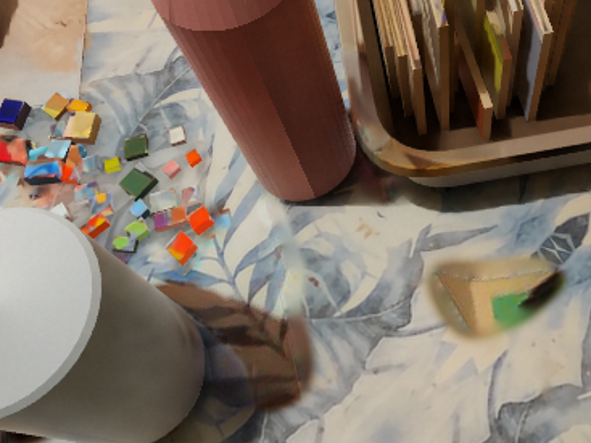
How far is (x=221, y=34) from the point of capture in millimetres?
322

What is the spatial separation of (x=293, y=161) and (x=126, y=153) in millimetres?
167

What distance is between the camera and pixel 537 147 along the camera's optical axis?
40.0 centimetres

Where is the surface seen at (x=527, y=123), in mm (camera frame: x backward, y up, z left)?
(-469, 73, -171)

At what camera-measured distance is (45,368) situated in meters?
0.302

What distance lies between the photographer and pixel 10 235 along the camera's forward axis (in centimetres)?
33.5

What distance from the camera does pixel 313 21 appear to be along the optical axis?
0.355 metres

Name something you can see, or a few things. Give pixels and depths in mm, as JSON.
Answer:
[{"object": "tile slab", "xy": [390, 70], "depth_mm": 471}]

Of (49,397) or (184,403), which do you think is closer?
(49,397)

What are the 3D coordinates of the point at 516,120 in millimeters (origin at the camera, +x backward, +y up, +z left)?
(-472, 76, -163)

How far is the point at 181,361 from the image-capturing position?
406 millimetres

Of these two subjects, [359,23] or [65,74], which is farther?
[65,74]

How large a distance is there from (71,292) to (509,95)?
0.324m

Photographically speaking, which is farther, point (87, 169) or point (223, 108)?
point (87, 169)

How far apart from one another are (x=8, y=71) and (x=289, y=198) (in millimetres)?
291

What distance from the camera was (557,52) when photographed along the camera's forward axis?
0.443 metres

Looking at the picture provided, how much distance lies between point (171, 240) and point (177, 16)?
0.672 ft

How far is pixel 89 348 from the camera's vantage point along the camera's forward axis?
1.012ft
